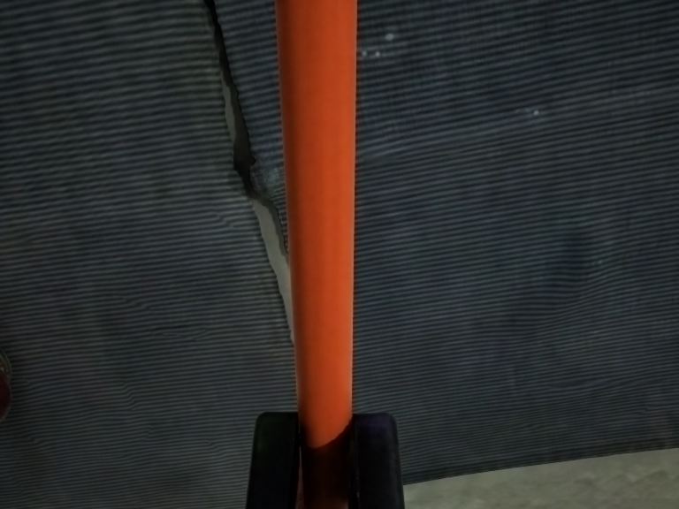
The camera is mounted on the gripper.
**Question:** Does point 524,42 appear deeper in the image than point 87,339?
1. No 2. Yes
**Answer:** 1.

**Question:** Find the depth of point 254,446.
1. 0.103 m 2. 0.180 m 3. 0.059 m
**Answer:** 1.

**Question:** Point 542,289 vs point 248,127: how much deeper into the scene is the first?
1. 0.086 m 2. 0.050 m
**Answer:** 2.

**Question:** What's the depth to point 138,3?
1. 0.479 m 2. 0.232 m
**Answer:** 2.

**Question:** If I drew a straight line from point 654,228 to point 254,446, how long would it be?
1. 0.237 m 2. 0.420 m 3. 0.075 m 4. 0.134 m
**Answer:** 1.

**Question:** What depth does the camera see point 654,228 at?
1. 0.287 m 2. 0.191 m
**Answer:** 1.

